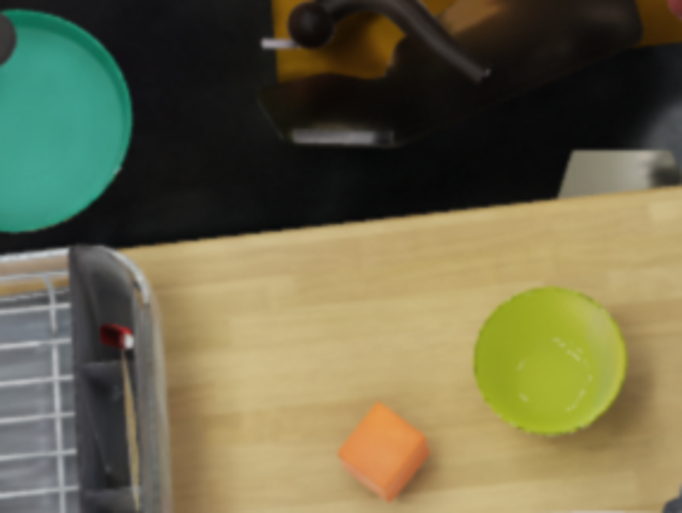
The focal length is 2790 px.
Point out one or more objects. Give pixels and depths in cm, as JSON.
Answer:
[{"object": "orange block", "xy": [394, 461], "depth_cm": 217.0}, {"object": "yellow-green bowl", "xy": [535, 332], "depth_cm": 223.3}, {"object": "green plate", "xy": [60, 149], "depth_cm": 222.9}]

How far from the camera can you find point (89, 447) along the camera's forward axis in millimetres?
2126

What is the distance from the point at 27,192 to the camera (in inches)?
87.37

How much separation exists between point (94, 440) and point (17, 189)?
218 millimetres

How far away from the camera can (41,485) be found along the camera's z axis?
2.210m

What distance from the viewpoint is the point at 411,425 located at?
217.9 centimetres

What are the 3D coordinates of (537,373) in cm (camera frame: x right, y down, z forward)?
(15.7, 9.3, 223.1)

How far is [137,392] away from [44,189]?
0.702 ft

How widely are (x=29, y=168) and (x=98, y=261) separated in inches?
4.49

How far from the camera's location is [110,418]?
2.191 meters

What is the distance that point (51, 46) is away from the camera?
2.253 meters

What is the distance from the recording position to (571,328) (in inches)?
87.65

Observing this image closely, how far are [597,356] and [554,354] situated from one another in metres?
0.036

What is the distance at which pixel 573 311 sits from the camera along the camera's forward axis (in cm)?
221.1

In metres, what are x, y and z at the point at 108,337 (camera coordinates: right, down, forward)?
(-0.181, 0.063, 2.181)
